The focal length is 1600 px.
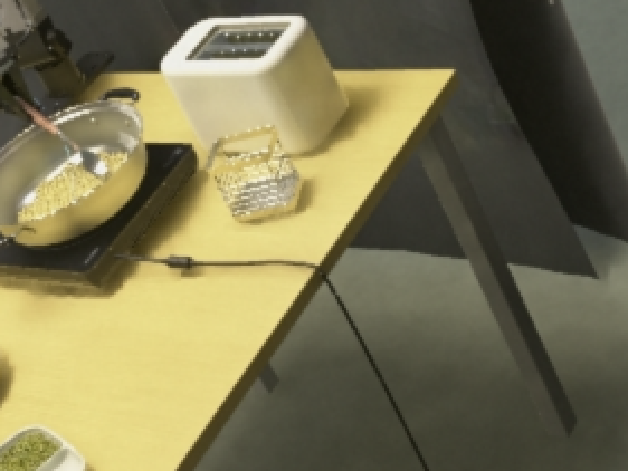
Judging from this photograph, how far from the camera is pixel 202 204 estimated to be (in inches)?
91.46

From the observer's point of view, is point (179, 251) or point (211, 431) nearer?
point (211, 431)

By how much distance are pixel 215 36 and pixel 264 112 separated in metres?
0.166

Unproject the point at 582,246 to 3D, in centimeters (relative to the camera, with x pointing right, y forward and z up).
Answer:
(49.5, 294.5, -2.1)

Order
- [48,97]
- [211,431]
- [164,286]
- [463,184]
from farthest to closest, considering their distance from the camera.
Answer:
[48,97] → [463,184] → [164,286] → [211,431]

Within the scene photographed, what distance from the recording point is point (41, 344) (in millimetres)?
2213

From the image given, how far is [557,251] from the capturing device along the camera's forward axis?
2.997m

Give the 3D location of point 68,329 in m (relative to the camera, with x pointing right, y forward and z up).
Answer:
(-0.336, 2.216, -0.128)

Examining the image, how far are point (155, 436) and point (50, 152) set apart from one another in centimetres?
63.9

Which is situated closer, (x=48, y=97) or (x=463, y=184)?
(x=463, y=184)

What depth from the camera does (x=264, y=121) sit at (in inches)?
90.07

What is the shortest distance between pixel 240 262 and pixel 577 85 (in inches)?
35.00

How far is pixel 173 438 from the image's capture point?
1.943 meters

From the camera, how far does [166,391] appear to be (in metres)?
2.019

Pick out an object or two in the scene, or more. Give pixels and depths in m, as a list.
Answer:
- white toaster (296, 83): 2.250 m
- silver wire utensil holder (244, 202): 2.265 m

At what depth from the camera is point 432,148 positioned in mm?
2358

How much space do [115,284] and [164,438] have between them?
14.34 inches

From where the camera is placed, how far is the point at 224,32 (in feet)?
7.745
